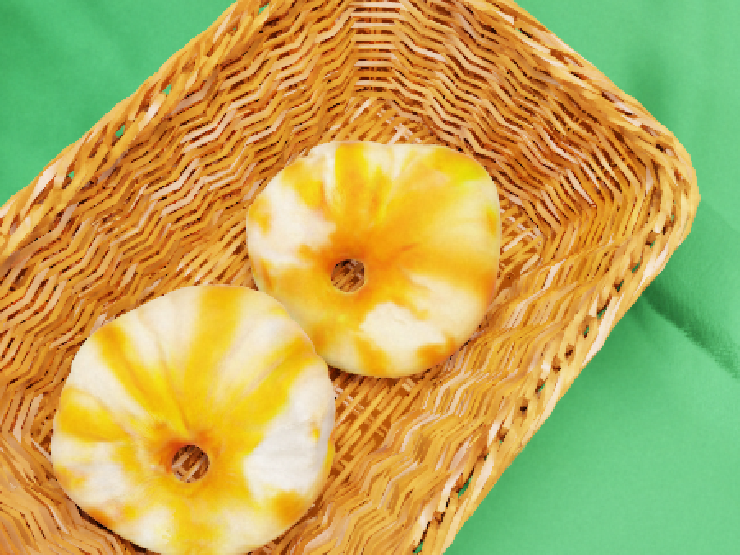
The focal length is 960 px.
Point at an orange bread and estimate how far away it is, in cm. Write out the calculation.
Position in the image: (411, 288)
Endpoints: (249, 259), (498, 259)
Apparent size = 498 - 249 = 249 px
Physical size ≈ 10.6 cm
Distance from the camera = focal length · physical size / apparent size = 960 · 10.6 / 249 = 40.9 cm
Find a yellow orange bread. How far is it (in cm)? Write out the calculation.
Position in the image: (261, 483)
Endpoints: (155, 551), (243, 287)
Apparent size = √((243 - 155)² + (551 - 287)²) = 278 px
Physical size ≈ 10.7 cm
Distance from the camera = focal length · physical size / apparent size = 960 · 10.7 / 278 = 36.9 cm
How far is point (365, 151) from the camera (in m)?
0.407
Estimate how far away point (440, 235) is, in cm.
39.6
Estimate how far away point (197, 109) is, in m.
0.385
